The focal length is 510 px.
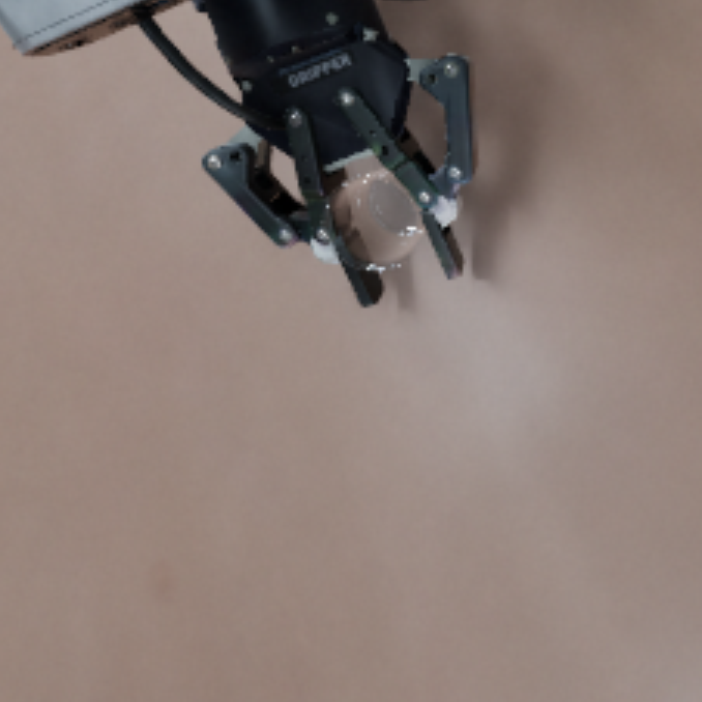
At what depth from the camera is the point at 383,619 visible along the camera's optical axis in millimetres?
323

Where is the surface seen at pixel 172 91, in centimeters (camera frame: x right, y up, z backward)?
(-11.9, 19.2, -38.3)

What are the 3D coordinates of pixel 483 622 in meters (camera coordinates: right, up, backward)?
(0.076, -0.125, -0.297)

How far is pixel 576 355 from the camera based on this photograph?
262 mm

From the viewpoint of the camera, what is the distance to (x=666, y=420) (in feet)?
0.797

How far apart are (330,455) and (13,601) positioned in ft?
0.712

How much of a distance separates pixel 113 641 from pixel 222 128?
0.996ft

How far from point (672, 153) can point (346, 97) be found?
175 mm

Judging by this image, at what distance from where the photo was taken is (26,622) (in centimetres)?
43.3

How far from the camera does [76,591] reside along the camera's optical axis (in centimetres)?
41.6

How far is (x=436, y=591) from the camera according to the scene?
308mm

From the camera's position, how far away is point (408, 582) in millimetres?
315

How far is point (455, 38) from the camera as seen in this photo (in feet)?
0.918
